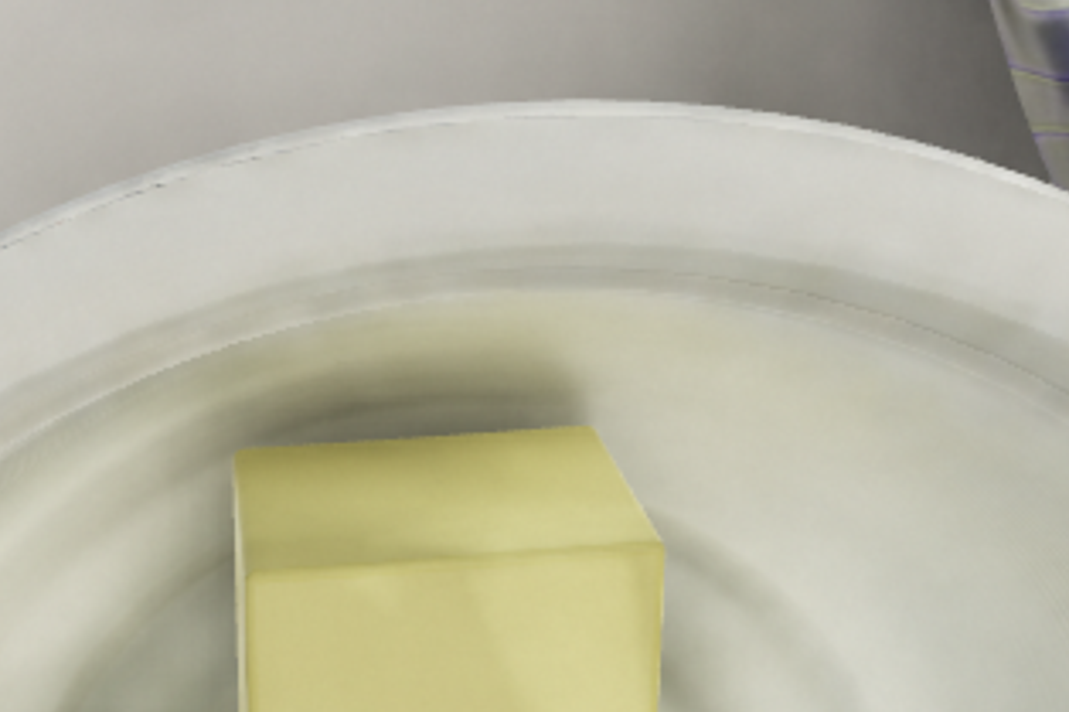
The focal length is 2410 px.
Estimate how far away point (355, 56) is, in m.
0.189
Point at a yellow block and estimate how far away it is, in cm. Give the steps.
Location: (372, 642)
Opposite edges: (238, 698), (659, 670)
Size in pixels = √((659 − 238)² + (698 − 670)²) = 422 px
Real size ≈ 2.9 cm
Depth = focal length × real size ÷ size in pixels = 2410 × 2.9 ÷ 422 = 16.6 cm
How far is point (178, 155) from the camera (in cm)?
19.1
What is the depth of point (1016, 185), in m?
0.134
